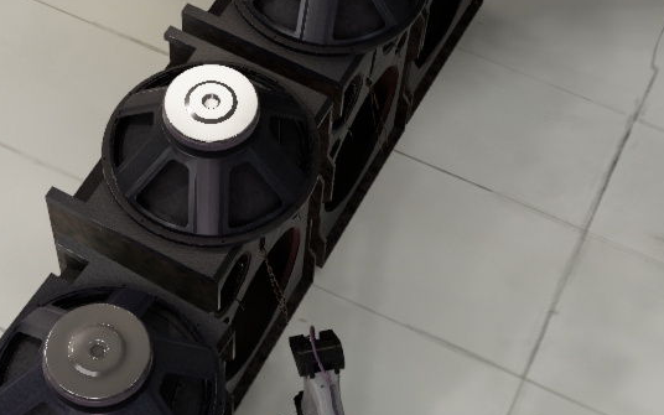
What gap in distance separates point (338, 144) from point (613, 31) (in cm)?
122.1

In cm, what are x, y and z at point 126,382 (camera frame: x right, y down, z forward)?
(-36.2, 30.9, 255.3)

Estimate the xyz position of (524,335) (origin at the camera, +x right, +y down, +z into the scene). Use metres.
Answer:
(0.502, 0.333, 3.819)

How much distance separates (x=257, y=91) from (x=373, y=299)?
103.1 cm

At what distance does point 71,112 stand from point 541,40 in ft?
4.592

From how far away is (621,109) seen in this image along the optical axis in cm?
421.2

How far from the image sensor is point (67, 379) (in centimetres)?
254.7

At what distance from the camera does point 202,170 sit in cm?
286.7

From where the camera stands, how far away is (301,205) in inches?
116.67

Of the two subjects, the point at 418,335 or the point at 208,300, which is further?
the point at 418,335

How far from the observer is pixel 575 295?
3.889m

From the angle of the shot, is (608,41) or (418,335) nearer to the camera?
(418,335)

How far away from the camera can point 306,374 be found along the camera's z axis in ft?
9.589

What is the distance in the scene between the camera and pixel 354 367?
12.269ft

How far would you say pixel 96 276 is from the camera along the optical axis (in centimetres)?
286.7

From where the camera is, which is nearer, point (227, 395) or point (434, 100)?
point (227, 395)

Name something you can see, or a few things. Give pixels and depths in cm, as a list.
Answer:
- woofer (244, 157): 288.4 cm

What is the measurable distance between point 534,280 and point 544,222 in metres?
0.186
